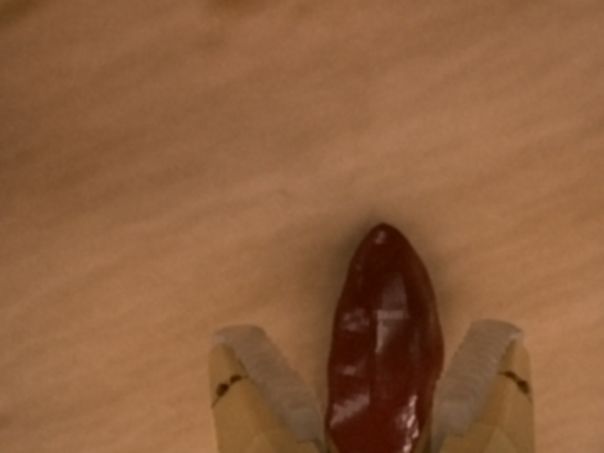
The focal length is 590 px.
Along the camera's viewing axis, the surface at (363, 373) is 9.3 inches out.
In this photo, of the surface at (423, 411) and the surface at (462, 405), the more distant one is the surface at (423, 411).
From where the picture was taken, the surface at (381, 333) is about 9.1 inches away.
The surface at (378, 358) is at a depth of 9.2 inches.
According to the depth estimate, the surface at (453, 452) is 4.7 inches from the camera.
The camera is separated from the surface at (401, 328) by 9.1 inches.
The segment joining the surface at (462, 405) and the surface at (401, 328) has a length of 4.1 inches.
